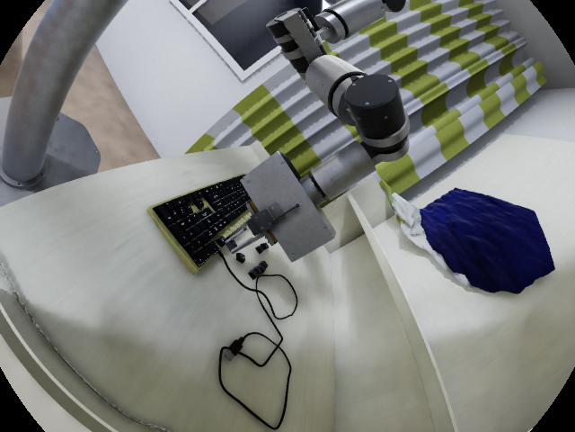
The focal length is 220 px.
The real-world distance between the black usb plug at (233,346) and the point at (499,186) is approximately 95.3 cm.
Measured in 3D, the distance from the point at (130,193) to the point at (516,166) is 118.3 cm.
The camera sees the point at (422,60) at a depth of 83.0 cm.
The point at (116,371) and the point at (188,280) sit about 17.4 cm from each other.
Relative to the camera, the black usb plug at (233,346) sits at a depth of 27.9 cm.
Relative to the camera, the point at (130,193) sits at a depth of 28.1 cm.
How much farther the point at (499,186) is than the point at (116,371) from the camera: 42.3 cm.
